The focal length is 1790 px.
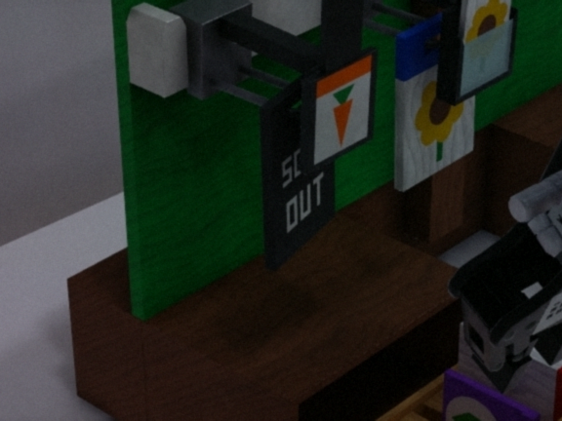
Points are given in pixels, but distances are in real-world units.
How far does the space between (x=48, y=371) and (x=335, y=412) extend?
14.0 cm

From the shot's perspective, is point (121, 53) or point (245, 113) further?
point (245, 113)

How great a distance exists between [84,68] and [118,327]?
23.4cm

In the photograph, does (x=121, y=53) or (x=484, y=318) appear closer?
(x=484, y=318)

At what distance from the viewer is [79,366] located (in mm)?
809

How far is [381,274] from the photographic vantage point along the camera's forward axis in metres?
0.788

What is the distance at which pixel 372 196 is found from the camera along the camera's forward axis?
0.856 meters

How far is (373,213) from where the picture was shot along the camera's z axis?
86.2 centimetres

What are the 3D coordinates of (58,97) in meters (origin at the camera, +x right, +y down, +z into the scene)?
(-0.120, -0.060, 0.962)

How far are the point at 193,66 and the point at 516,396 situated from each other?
20.2 cm

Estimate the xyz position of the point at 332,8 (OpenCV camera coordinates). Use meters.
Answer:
(0.018, -0.072, 0.635)

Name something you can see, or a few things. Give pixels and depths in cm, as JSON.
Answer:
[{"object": "hook", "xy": [462, 64], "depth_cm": 70.2}, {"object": "carrot display holder", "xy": [325, 86], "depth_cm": 65.0}]

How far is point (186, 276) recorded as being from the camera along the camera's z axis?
76.9cm

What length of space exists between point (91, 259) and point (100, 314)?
0.146 meters

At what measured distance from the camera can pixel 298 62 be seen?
2.175 feet

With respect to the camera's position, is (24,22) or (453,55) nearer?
(453,55)

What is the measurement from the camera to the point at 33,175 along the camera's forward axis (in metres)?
0.971

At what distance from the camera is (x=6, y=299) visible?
893mm
